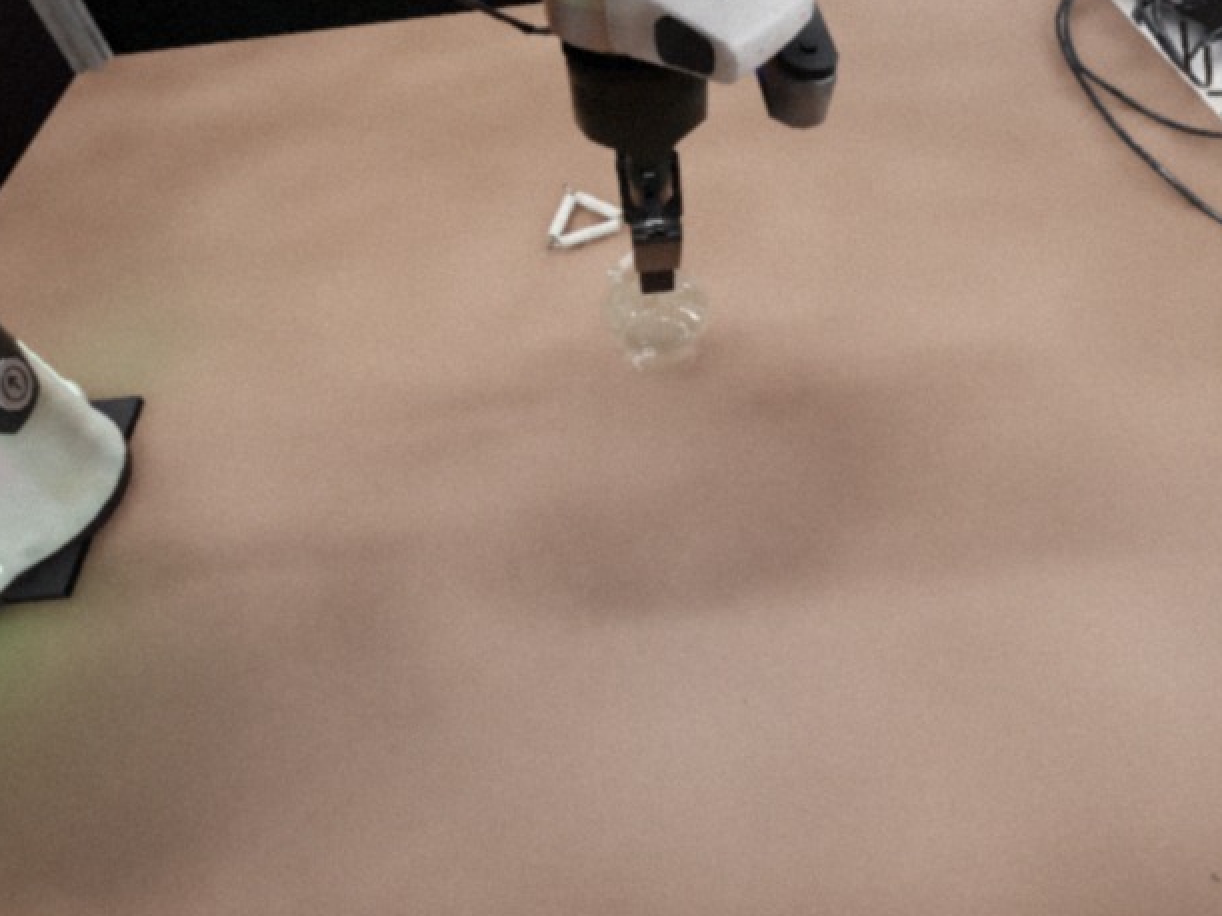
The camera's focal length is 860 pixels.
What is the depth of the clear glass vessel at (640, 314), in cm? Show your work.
Actual span ≈ 7.6 cm
Opposite edges: (600, 302), (703, 334)
Span in the image = √((703 - 600)² + (334 - 302)²) = 108 px
Distance from the camera = focal length × actual span / span in the image = 860 × 7.6 / 108 = 60.5 cm
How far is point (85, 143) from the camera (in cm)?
96.1
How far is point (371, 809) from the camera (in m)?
0.473
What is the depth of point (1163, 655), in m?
0.482
